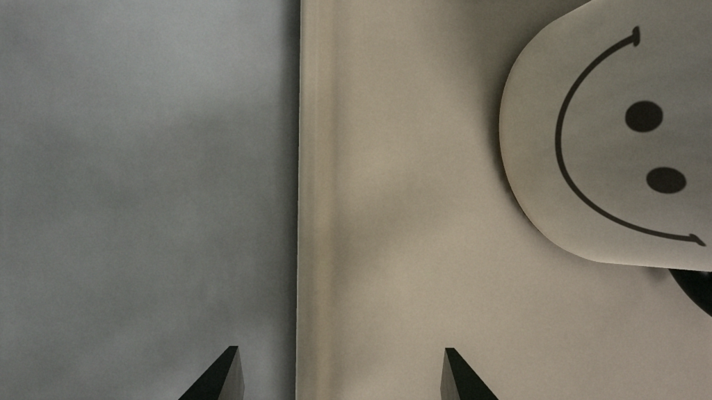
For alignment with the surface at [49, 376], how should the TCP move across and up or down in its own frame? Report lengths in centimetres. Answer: Left 5.9 cm and down 1.1 cm
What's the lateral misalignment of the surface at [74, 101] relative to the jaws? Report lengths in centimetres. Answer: Left 5.6 cm
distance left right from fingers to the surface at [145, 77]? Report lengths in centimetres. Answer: Left 4.4 cm
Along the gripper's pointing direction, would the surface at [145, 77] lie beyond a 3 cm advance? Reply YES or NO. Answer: YES
